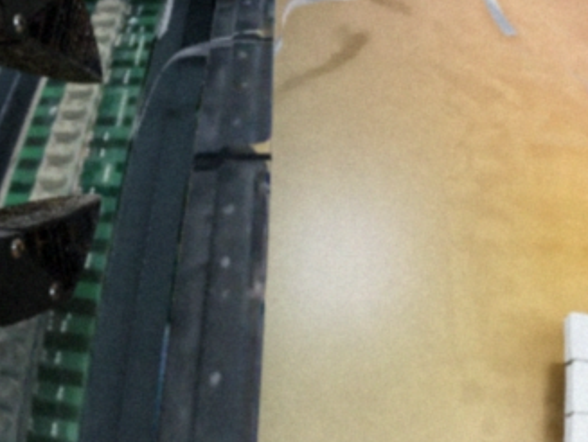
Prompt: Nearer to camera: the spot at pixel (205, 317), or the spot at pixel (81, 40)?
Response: spot at pixel (81, 40)

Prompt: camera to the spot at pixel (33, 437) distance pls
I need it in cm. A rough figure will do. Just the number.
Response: 18

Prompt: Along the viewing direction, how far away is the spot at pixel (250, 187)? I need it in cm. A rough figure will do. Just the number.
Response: 23

